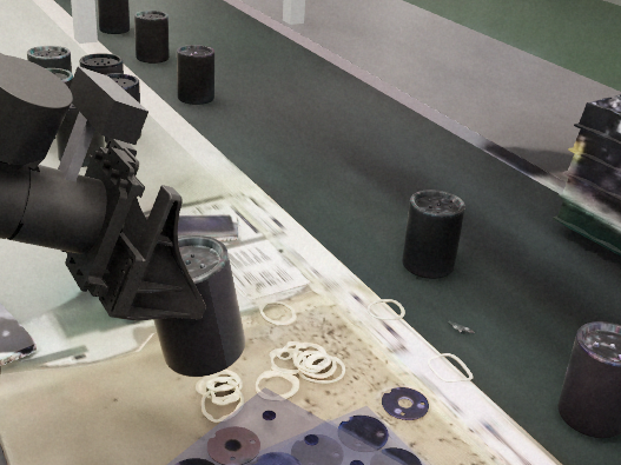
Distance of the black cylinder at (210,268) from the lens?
~25.8 inches
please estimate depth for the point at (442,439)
~30.6 inches
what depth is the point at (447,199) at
~42.3 inches
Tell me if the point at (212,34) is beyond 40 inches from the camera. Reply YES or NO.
YES
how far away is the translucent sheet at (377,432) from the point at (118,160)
~14.1 inches
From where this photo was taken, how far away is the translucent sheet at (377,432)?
~30.1 inches
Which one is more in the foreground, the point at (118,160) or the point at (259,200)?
The point at (118,160)
